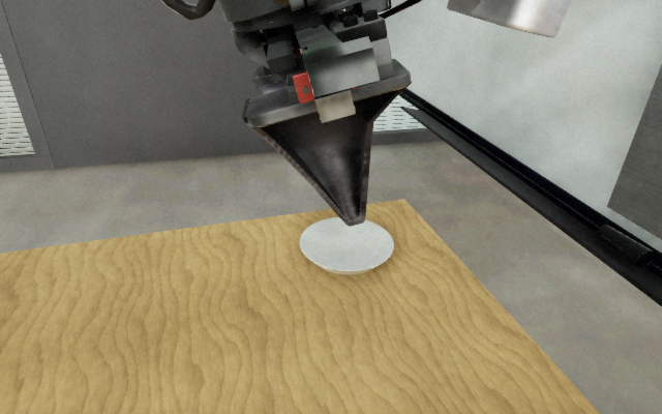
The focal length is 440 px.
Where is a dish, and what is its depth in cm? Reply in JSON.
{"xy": [370, 250], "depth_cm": 23.5}
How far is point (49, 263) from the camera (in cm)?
22.8
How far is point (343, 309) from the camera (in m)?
0.202
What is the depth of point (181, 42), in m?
1.788
